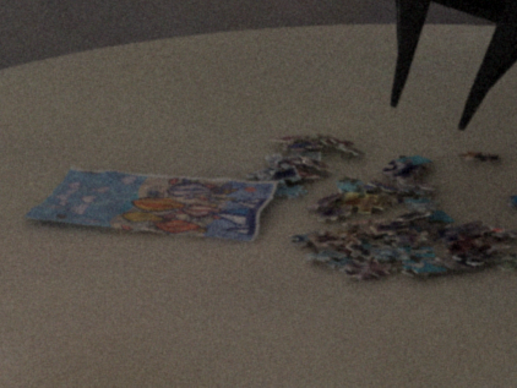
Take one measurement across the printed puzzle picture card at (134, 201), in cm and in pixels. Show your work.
Actual size ≈ 12.8 cm
Edges: (49, 195), (260, 211)
Size in the image = sqrt((260 - 49)^2 + (211 - 195)^2) = 212 px
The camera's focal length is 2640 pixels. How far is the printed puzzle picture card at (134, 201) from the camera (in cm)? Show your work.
Depth = focal length * actual size / size in the image = 2640 * 12.8 / 212 = 159.4 cm
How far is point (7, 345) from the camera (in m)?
1.346
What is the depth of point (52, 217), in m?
1.518
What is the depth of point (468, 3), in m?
1.505
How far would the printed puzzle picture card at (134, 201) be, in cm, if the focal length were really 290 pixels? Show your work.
Depth = focal length * actual size / size in the image = 290 * 12.8 / 212 = 17.5 cm
